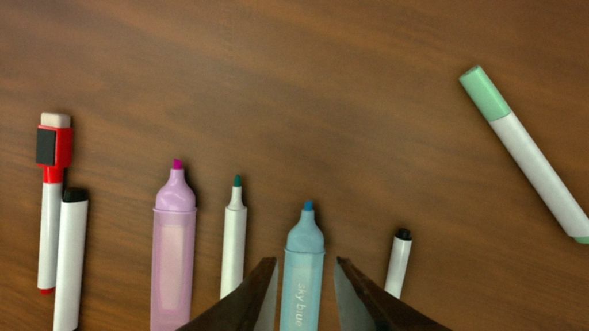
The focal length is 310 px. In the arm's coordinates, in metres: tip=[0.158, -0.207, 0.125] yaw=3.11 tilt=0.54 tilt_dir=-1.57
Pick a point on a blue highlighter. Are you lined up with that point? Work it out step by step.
Blue highlighter: pixel (299, 265)
Where the gripper would land: (303, 214)
Offset right in the picture ~ -0.002 m
Offset up in the picture ~ -0.029 m
Picture right, in the arm's axes = (cos(yaw), sin(yaw)) = (cos(3.11), sin(3.11)) = (-1.000, 0.032)
Picture up, in the arm's axes = (-sin(yaw), cos(yaw)) = (-0.032, -1.000)
Move = offset right * picture right + offset up * picture up = -0.002 * (-1.000, 0.032) + (-0.029) * (-0.032, -1.000) = (0.003, 0.029) m
Goal = tip + move = (0.158, -0.207) + (0.003, 0.029) = (0.161, -0.178) m
Distance to move = sqrt(0.003**2 + 0.029**2) = 0.029 m
Lined up (within 0.02 m)? 0.029 >= 0.02, so no
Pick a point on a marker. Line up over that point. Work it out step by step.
Marker: pixel (527, 147)
Where the gripper would land: (303, 214)
Offset right in the picture ~ 0.123 m
Offset up in the picture ~ 0.040 m
Picture right, in the arm's axes = (cos(yaw), sin(yaw)) = (cos(3.11), sin(3.11)) = (-1.000, 0.032)
Picture up, in the arm's axes = (-sin(yaw), cos(yaw)) = (-0.032, -1.000)
Move = offset right * picture right + offset up * picture up = 0.123 * (-1.000, 0.032) + 0.040 * (-0.032, -1.000) = (-0.124, -0.036) m
Goal = tip + move = (0.158, -0.207) + (-0.124, -0.036) = (0.034, -0.243) m
Distance to move = sqrt((-0.124)**2 + (-0.036)**2) = 0.129 m
Lined up before the move (within 0.02 m)? 0.129 >= 0.02, so no
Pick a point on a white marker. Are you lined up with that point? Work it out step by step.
White marker: pixel (67, 235)
Where the gripper would land: (303, 214)
Offset right in the picture ~ -0.139 m
Offset up in the picture ~ -0.013 m
Picture right, in the arm's axes = (cos(yaw), sin(yaw)) = (cos(3.11), sin(3.11)) = (-1.000, 0.032)
Picture up, in the arm's axes = (-sin(yaw), cos(yaw)) = (-0.032, -1.000)
Move = offset right * picture right + offset up * picture up = -0.139 * (-1.000, 0.032) + (-0.013) * (-0.032, -1.000) = (0.139, 0.009) m
Goal = tip + move = (0.158, -0.207) + (0.139, 0.009) = (0.297, -0.198) m
Distance to move = sqrt(0.139**2 + 0.009**2) = 0.139 m
Lined up (within 0.02 m)? 0.139 >= 0.02, so no
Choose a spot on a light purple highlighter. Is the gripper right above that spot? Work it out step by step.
Light purple highlighter: pixel (168, 287)
Where the gripper would land: (303, 214)
Offset right in the picture ~ -0.080 m
Offset up in the picture ~ -0.044 m
Picture right, in the arm's axes = (cos(yaw), sin(yaw)) = (cos(3.11), sin(3.11)) = (-1.000, 0.032)
Picture up, in the arm's axes = (-sin(yaw), cos(yaw)) = (-0.032, -1.000)
Move = offset right * picture right + offset up * picture up = -0.080 * (-1.000, 0.032) + (-0.044) * (-0.032, -1.000) = (0.081, 0.041) m
Goal = tip + move = (0.158, -0.207) + (0.081, 0.041) = (0.239, -0.166) m
Distance to move = sqrt(0.081**2 + 0.041**2) = 0.091 m
Lined up (within 0.02 m)? 0.091 >= 0.02, so no
